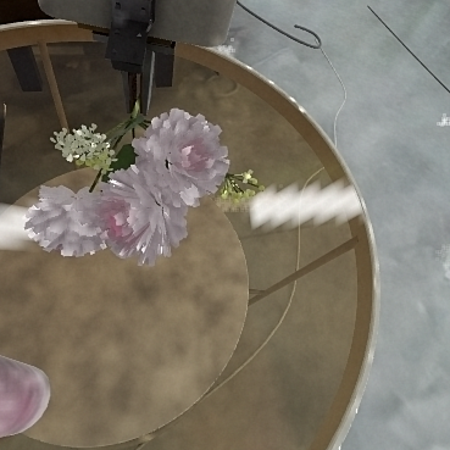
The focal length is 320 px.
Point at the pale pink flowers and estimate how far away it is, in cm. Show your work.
Position in the image: (188, 160)
Endpoints: (40, 245), (212, 123)
Apparent size = sqrt((212 - 40)**2 + (245 - 123)**2) = 211 px
Physical size ~ 14.3 cm
Distance = focal length * physical size / apparent size = 320 * 14.3 / 211 = 21.7 cm
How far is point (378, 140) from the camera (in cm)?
117.3
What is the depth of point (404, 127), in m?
1.242
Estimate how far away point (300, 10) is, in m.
1.625
